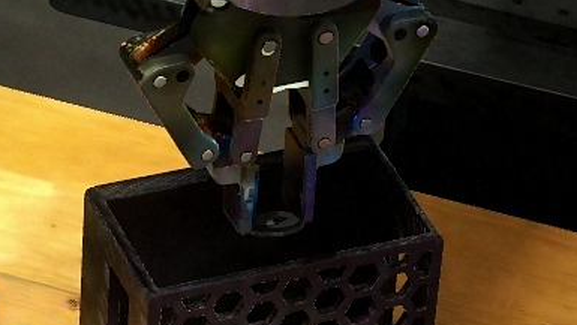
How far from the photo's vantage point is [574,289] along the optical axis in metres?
1.733

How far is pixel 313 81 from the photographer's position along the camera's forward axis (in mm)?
1488

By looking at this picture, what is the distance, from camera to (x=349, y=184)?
159.4cm

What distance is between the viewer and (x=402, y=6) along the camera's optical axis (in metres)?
1.500

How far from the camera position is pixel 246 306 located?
1.518 m

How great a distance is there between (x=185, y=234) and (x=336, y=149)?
0.289ft

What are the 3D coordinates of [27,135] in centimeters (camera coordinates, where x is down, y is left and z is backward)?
(-1.3, 13.0, -180.5)

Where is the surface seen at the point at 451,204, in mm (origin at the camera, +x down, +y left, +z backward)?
(21, -80, -1781)

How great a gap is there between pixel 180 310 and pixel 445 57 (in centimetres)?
45.1

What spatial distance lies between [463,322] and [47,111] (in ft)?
0.834

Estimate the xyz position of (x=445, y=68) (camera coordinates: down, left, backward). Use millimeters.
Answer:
(-50, -83, -1915)

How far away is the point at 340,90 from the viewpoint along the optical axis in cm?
152.5

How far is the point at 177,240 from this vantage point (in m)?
1.573

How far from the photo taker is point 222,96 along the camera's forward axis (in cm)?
150.9

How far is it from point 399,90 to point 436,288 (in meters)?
0.095

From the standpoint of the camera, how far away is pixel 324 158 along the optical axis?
60.10 inches
